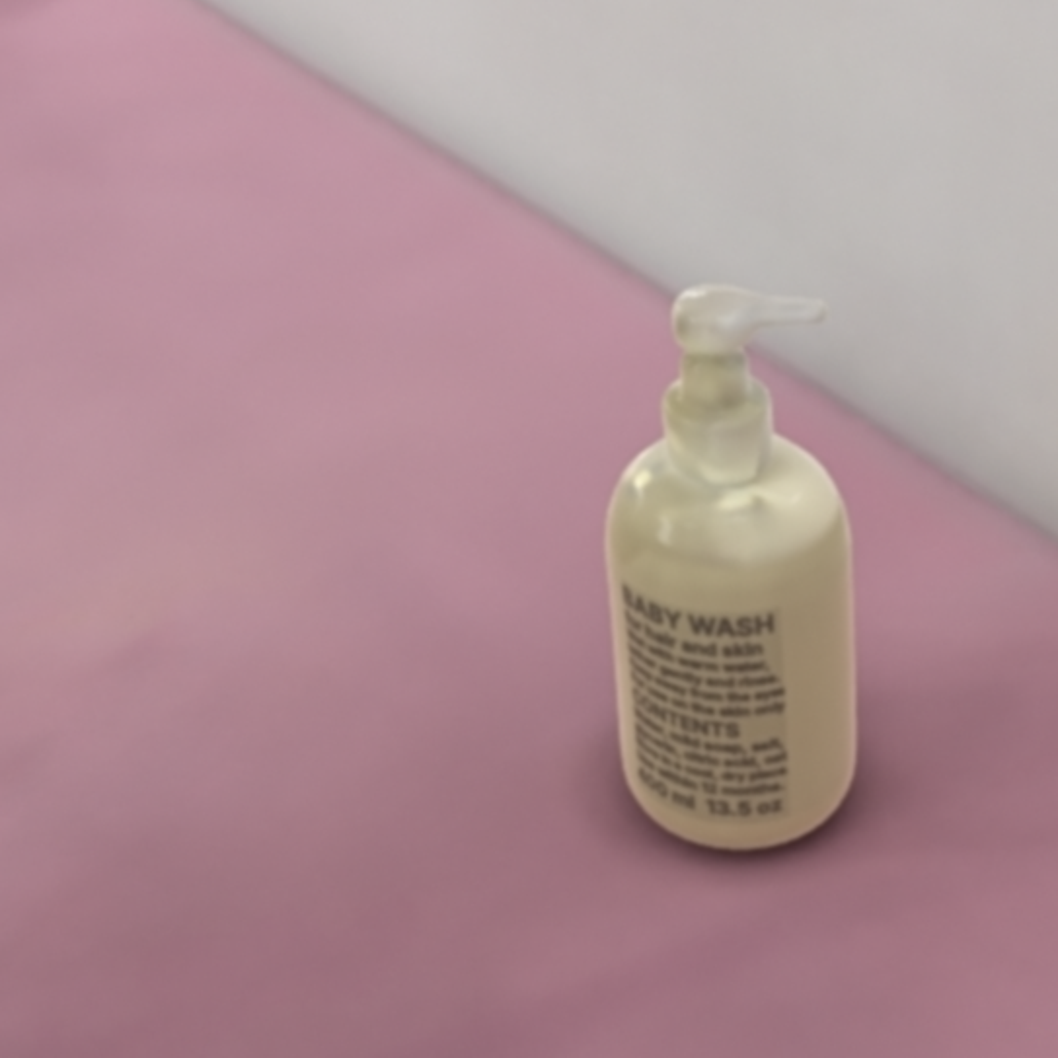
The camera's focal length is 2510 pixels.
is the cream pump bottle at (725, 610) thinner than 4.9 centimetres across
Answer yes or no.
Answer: No
